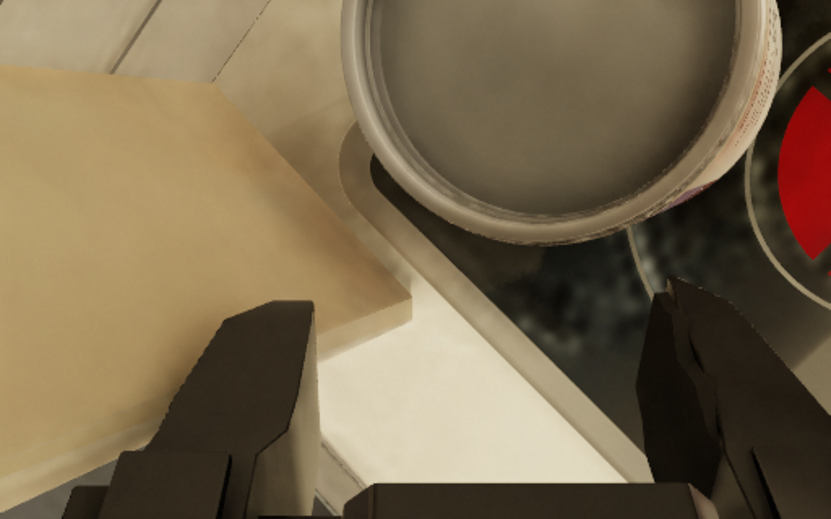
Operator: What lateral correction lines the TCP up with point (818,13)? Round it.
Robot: 6 centimeters to the right
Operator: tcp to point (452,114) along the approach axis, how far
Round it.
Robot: around 3 centimeters
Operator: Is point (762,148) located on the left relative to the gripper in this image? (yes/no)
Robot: no
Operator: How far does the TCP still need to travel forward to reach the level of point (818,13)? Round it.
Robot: around 6 centimeters
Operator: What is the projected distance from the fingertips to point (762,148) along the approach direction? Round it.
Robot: around 5 centimeters
